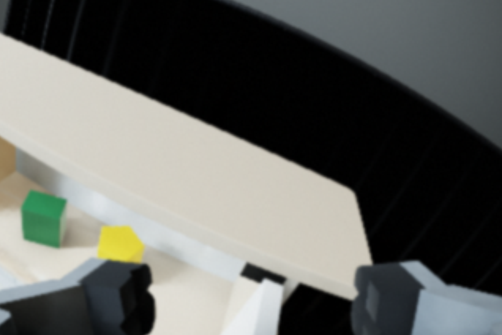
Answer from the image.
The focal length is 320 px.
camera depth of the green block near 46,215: 21.9 cm.
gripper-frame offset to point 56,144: Left by 11.3 cm; up by 3.4 cm; forward by 8.2 cm.
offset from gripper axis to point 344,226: Right by 5.5 cm; down by 2.4 cm.
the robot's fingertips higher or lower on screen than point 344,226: Lower.
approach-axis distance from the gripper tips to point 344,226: 13.9 cm.
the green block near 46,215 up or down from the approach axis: Down.
